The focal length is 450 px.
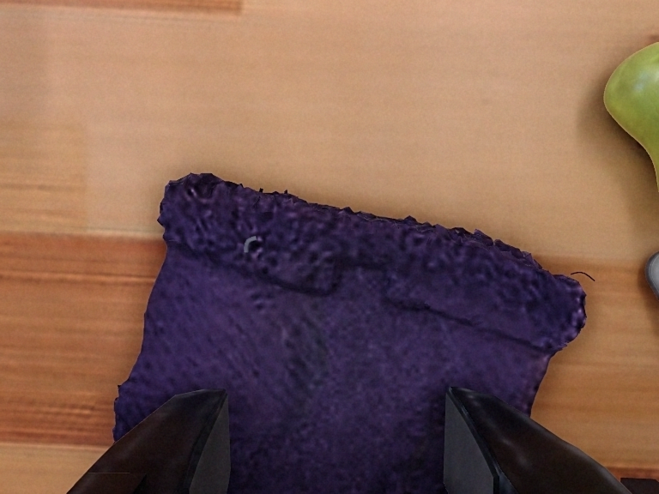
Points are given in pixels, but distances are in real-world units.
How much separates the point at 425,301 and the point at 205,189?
60 millimetres

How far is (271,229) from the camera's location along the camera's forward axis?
0.354 feet

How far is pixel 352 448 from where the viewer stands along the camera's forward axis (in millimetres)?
115

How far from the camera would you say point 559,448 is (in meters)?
0.077

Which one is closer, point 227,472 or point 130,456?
point 130,456

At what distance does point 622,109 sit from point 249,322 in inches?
4.13

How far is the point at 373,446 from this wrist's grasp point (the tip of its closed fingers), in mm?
13

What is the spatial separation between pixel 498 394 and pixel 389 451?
0.032m

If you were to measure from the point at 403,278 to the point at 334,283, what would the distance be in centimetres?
1.7

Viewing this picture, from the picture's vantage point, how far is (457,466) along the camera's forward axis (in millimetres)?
98

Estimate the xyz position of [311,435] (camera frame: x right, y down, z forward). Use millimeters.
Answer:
(-5, 48, 115)

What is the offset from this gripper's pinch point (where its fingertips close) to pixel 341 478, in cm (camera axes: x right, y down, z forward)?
(0.1, 1.4, 0.8)

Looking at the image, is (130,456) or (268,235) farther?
(268,235)

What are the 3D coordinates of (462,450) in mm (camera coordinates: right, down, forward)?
(28, 43, 94)

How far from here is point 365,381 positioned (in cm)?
11.4

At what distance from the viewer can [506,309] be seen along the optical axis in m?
0.110

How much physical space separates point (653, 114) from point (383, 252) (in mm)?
70

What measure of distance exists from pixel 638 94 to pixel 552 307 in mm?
53

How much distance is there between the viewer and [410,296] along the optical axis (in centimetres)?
10.9

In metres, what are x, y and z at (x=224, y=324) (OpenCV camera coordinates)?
(-0.026, 0.019, 0.113)

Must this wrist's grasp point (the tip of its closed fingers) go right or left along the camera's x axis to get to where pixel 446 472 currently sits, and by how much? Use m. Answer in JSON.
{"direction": "right", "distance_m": 0.026}

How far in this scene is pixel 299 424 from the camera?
115mm

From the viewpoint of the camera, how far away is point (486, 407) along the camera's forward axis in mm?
95

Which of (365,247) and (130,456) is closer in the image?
(130,456)
